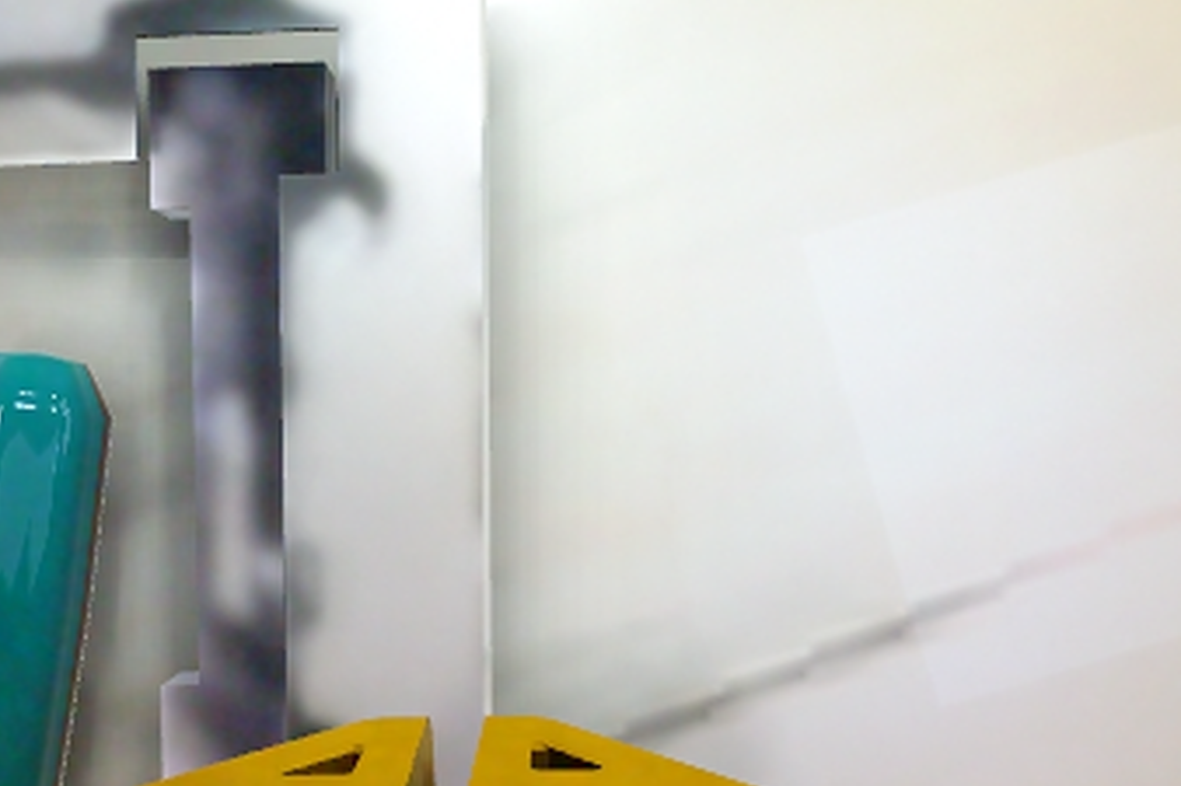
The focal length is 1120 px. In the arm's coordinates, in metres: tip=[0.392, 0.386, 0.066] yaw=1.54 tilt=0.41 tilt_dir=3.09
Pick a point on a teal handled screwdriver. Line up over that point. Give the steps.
Teal handled screwdriver: pixel (15, 679)
Where the gripper would land: (497, 595)
Error right in the picture ≈ -0.065 m
Error up in the picture ≈ -0.008 m
Picture right, in the arm's axes = (cos(yaw), sin(yaw)) = (cos(1.54), sin(1.54)) = (0.031, 1.000)
Picture up, in the arm's axes = (-sin(yaw), cos(yaw)) = (-1.000, 0.031)
Move = error right * picture right + error up * picture up = -0.065 * (0.031, 1.000) + (-0.008) * (-1.000, 0.031) = (0.006, -0.065) m
Goal = tip + move = (0.392, 0.386) + (0.006, -0.065) = (0.398, 0.321) m
Distance to move = sqrt(0.006^2 + (-0.065)^2) = 0.065 m
Lined up already (within 0.02 m)? 0.065 >= 0.02, so no
